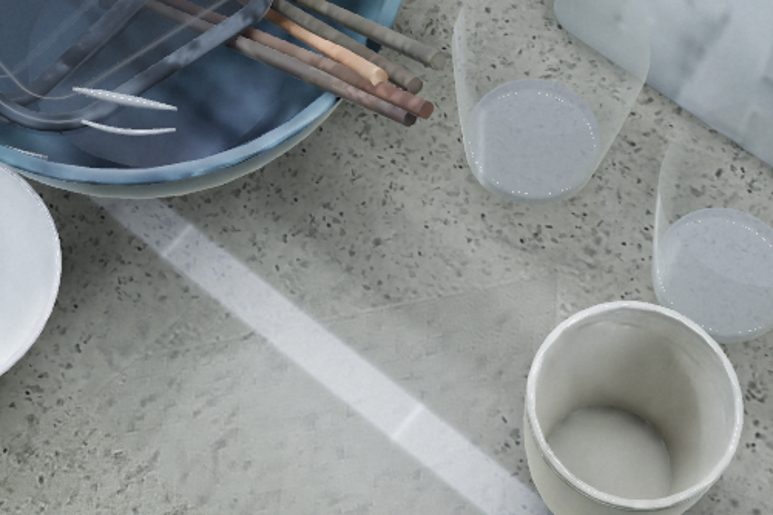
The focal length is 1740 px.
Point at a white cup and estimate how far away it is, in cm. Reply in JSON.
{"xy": [622, 397], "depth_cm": 80.5}
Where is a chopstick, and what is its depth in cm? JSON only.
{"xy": [343, 90], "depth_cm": 76.5}
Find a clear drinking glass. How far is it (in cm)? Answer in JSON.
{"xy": [739, 261], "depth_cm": 84.0}
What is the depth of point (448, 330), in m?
0.84
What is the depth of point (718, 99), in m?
0.87
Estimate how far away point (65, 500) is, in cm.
80.2
